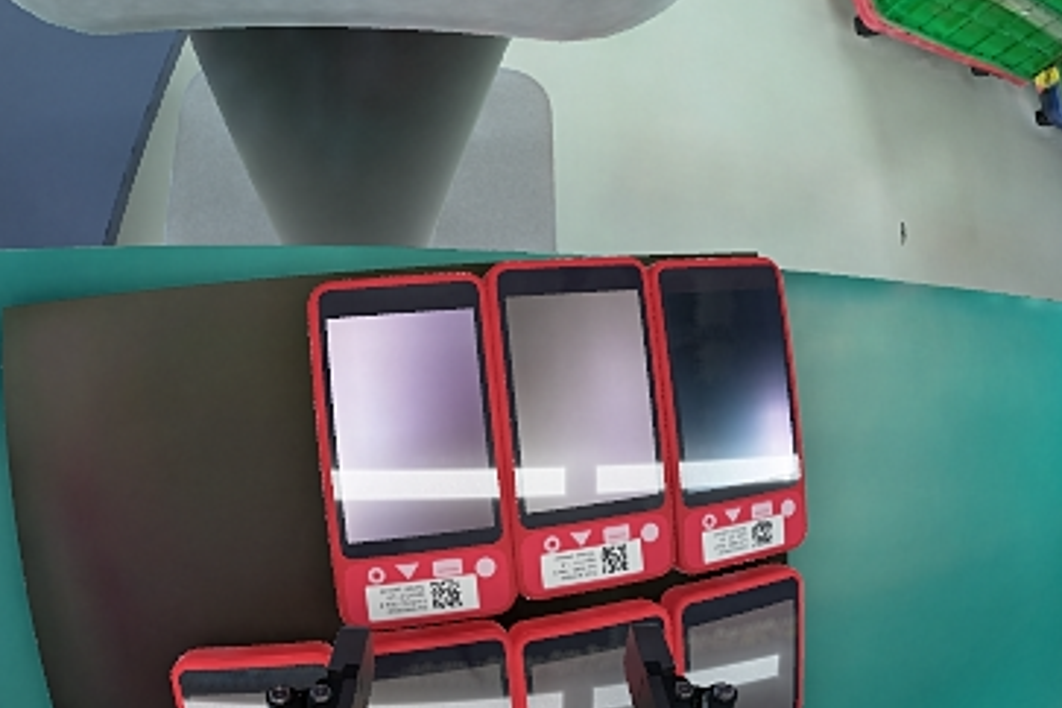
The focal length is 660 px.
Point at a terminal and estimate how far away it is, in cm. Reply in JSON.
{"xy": [428, 343], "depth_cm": 22.3}
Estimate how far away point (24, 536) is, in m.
0.20
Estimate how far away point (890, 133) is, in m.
1.24
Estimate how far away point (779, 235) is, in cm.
114.6
